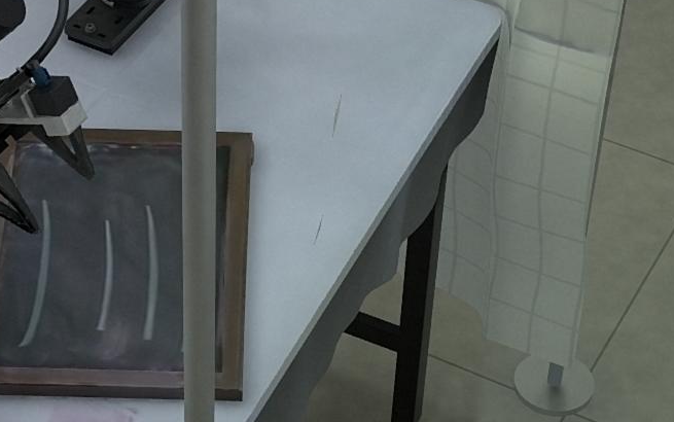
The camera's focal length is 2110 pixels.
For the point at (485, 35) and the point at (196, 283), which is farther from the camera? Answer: point at (485, 35)
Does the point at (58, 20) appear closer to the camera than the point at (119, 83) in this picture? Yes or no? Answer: yes
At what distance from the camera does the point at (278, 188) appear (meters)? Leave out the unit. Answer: 2.39
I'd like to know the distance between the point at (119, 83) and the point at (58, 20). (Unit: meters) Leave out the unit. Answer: 0.64
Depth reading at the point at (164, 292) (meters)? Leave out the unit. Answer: 2.24
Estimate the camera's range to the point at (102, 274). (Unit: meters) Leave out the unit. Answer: 2.26
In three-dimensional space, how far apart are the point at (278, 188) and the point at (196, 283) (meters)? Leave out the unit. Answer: 0.96
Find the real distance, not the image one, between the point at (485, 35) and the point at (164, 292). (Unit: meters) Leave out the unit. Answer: 0.60
